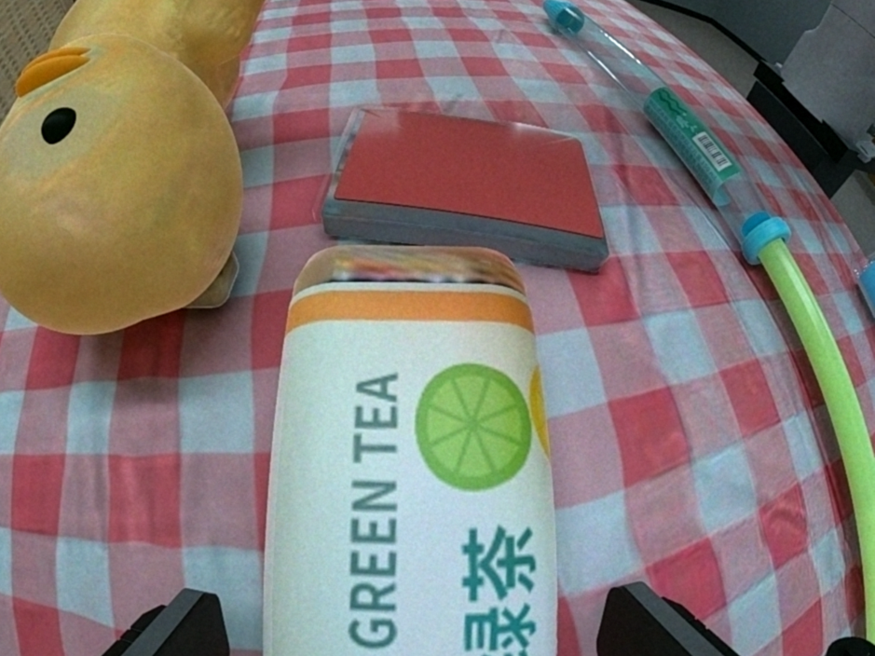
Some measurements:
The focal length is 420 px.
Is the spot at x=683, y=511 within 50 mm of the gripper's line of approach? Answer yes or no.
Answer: No
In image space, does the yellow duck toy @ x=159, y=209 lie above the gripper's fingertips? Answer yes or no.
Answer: Yes.
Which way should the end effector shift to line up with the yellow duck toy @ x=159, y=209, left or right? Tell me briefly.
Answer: Going by the photo, left.
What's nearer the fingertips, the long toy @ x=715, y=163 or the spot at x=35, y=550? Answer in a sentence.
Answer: I'd say the spot at x=35, y=550.
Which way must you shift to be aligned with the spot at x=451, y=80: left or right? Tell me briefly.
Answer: Right, I think.
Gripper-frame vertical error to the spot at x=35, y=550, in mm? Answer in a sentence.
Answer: Move 19 mm down.
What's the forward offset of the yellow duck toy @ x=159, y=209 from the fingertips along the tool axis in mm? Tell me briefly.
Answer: 7 mm.
